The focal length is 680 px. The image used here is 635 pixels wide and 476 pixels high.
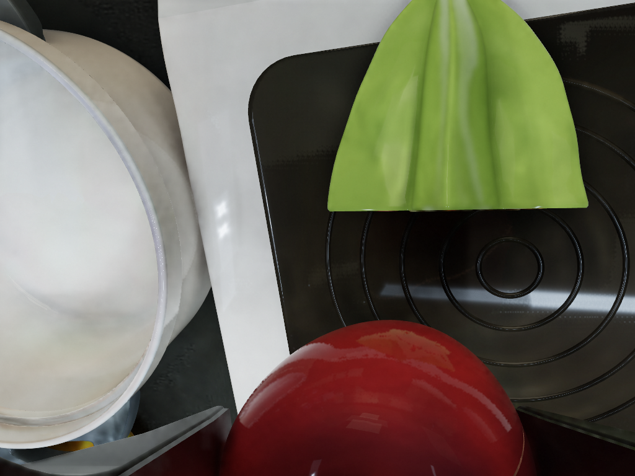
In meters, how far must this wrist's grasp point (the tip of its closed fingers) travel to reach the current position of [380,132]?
0.057

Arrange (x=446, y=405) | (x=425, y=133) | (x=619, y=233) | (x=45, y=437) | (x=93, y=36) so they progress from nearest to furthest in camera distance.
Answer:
(x=446, y=405) → (x=425, y=133) → (x=619, y=233) → (x=45, y=437) → (x=93, y=36)

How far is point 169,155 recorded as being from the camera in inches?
6.89

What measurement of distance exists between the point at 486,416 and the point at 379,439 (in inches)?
0.69

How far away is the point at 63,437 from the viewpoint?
18.2 centimetres

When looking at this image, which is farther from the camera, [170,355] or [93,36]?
[170,355]

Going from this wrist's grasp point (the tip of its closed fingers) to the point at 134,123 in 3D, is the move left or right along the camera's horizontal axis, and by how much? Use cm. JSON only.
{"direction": "left", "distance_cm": 5.4}

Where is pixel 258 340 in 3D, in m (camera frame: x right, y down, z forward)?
(-0.017, 0.029, 0.189)

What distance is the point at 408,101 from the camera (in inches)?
5.27

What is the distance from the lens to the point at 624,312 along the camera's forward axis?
0.161 metres

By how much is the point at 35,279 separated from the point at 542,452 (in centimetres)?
18.9

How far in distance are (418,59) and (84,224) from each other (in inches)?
5.52

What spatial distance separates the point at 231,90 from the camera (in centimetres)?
16.9

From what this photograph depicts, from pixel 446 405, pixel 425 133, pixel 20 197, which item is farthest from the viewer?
pixel 20 197

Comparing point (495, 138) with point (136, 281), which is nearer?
point (495, 138)

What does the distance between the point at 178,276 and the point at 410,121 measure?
7.1 cm

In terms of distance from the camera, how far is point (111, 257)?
22.9 centimetres

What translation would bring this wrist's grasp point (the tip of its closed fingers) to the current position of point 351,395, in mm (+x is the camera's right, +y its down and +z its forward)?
(-4, -13, -30)

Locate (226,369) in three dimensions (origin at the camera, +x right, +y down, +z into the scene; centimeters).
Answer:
(-3.2, 4.6, 23.5)

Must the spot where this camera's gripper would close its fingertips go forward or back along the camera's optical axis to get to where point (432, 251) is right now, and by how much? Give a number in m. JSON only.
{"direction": "forward", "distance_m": 0.039}

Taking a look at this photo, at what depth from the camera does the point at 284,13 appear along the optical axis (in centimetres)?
16.0

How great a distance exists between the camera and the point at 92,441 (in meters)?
0.193

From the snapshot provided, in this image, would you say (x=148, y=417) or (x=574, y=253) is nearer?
(x=574, y=253)

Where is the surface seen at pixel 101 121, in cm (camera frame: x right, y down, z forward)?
(-4.9, -2.6, 15.2)

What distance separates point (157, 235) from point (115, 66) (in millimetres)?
54

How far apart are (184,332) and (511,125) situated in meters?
0.146

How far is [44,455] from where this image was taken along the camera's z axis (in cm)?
20.6
